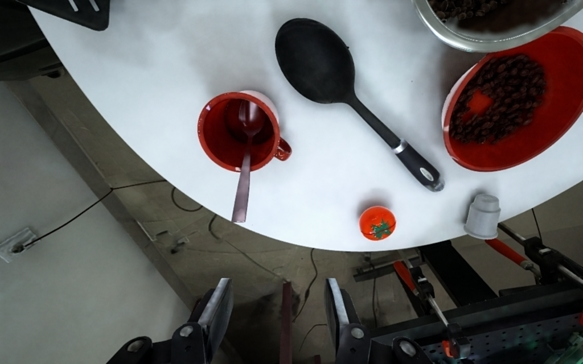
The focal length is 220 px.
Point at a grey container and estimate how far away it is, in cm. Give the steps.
Pixel: (478, 226)
Edges: (479, 238), (485, 194)
Apparent size = sqrt((485 - 479)^2 + (238 - 194)^2) = 44 px
Physical size ≈ 7.7 cm
Depth = focal length * physical size / apparent size = 220 * 7.7 / 44 = 38.5 cm
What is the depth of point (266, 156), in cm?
25.7
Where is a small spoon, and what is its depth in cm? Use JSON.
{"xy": [249, 120], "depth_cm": 29.6}
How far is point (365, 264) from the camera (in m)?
1.491
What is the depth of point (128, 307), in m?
1.144
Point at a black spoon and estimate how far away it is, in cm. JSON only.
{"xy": [323, 66], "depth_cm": 27.9}
